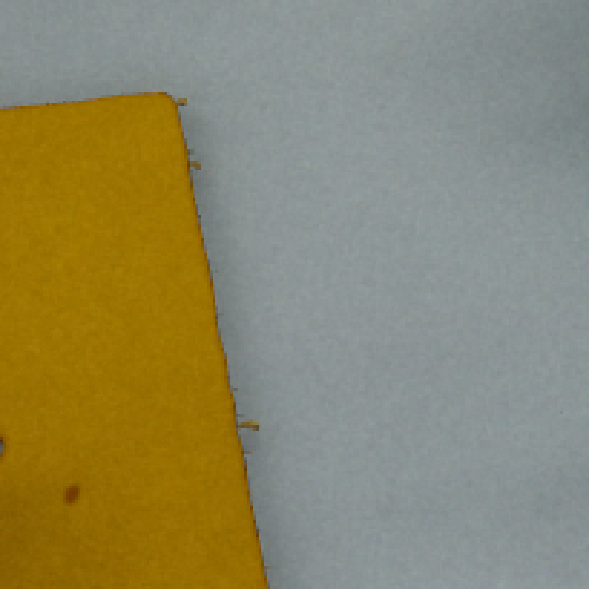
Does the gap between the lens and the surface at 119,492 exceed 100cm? no
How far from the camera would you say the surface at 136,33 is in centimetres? 76.4cm
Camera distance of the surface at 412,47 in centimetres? 76.5cm
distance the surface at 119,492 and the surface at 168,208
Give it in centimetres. 5.0cm
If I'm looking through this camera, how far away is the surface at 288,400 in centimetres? 73.0cm
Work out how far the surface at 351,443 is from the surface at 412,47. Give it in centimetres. 7.3cm
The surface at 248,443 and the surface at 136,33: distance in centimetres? 7.5cm
